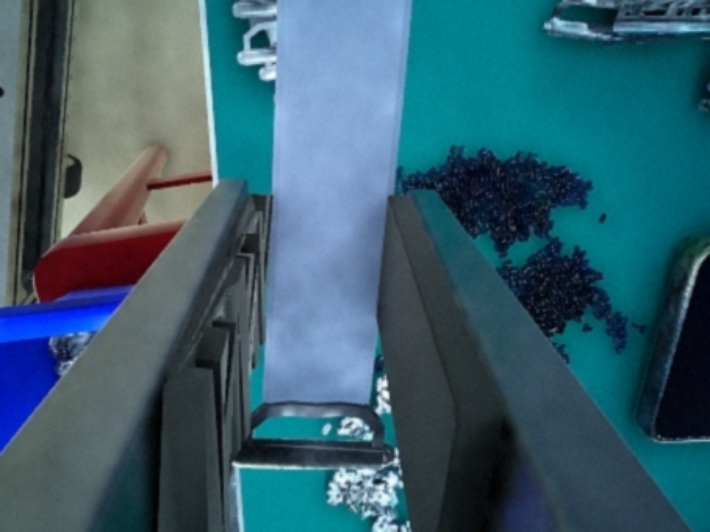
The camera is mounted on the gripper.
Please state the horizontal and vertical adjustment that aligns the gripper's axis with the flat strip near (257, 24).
Left: 1.9cm, up: 2.9cm
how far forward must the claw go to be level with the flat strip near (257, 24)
Approx. 9.1cm
